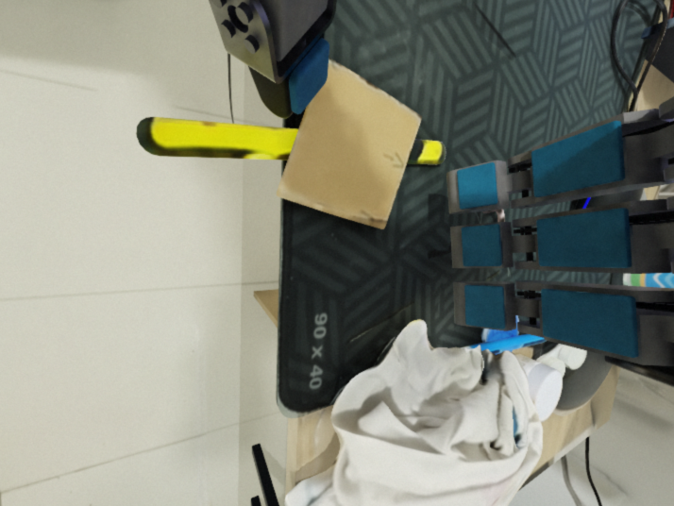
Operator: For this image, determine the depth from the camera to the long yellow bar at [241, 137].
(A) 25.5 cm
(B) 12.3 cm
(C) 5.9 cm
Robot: B
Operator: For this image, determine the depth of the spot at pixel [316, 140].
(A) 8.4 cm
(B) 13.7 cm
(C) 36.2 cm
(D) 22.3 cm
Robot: B
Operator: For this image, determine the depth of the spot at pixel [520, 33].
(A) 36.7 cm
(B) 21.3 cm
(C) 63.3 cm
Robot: B
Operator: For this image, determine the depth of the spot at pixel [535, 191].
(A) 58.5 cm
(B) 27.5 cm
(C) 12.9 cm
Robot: C
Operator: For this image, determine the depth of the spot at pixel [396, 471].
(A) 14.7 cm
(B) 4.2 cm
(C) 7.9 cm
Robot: A
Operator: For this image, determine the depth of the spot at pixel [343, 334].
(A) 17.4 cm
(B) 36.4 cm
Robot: A
